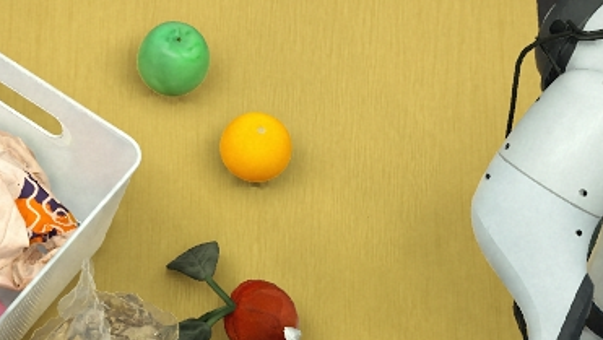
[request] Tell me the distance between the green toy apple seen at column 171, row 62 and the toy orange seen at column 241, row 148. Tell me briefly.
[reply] It comes to 0.12 m.
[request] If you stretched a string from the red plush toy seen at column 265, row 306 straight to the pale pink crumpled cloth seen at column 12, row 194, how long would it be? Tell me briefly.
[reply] Best guess: 0.28 m.
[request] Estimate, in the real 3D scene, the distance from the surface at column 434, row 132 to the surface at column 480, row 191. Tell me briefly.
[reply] Around 0.70 m, point to point.
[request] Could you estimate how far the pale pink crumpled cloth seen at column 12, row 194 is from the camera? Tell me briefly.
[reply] It's about 3.12 m away.
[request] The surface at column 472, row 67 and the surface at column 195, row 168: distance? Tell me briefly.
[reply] 0.37 m or so.
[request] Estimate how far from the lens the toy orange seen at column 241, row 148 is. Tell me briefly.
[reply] It's 3.27 m away.
